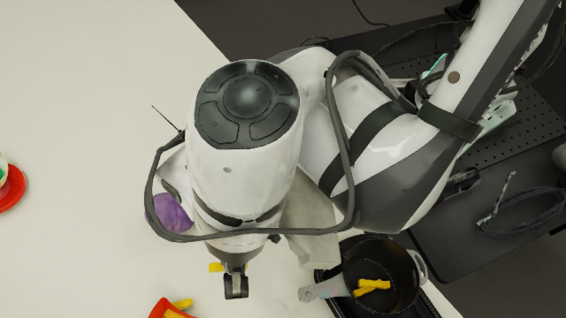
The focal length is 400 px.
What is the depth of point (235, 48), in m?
2.016
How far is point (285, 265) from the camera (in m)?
0.670
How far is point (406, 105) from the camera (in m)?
0.325
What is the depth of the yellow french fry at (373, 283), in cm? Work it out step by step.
Actual size ≈ 5.4 cm
Edges: (357, 282), (389, 285)
Apparent size = √((389 − 357)² + (285 − 282)²) = 32 px
Depth = focal length × actual size / apparent size = 400 × 5.4 / 32 = 67.5 cm
